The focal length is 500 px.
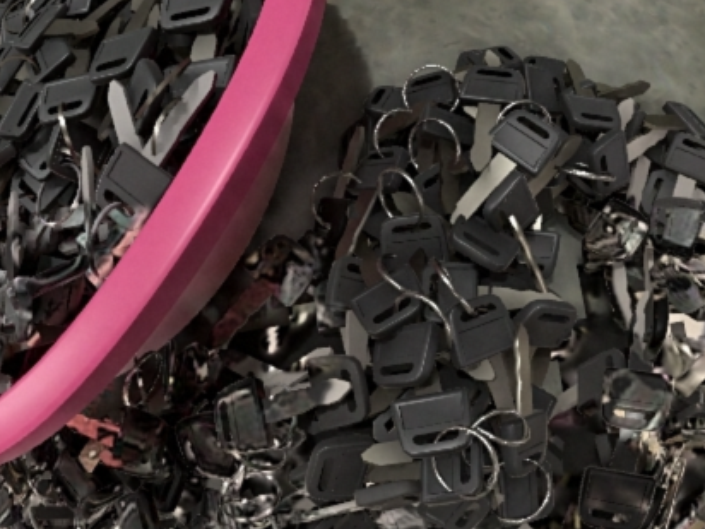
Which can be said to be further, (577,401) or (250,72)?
(577,401)

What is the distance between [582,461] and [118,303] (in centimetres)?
16.8

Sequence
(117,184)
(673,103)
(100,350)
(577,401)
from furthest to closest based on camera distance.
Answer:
(673,103) > (577,401) > (117,184) > (100,350)

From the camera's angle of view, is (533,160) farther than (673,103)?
No

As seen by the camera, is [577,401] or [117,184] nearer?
[117,184]

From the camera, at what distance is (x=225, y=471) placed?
0.563ft

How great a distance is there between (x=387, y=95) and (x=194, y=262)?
13.2cm

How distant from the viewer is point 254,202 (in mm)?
204

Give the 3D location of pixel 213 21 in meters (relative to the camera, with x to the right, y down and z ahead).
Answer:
(-0.049, -0.083, 0.154)

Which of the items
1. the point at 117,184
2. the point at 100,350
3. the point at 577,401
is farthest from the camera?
the point at 577,401

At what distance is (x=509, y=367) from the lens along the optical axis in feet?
0.553

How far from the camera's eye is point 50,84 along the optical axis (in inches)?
6.38

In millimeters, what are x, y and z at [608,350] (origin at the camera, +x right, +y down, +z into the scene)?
(98, 32, 173)

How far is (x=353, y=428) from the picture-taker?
0.171 meters

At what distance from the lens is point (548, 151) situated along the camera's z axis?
171 mm

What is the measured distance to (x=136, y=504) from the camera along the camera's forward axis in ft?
0.560

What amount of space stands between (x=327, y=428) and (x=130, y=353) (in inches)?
2.89

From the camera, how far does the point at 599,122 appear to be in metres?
0.181

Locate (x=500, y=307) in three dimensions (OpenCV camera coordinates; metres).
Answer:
(0.051, 0.014, 0.165)

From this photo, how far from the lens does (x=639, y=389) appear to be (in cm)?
14.6

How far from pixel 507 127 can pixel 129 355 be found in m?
0.152

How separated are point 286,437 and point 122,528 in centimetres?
8.5

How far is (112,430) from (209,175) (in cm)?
11.5
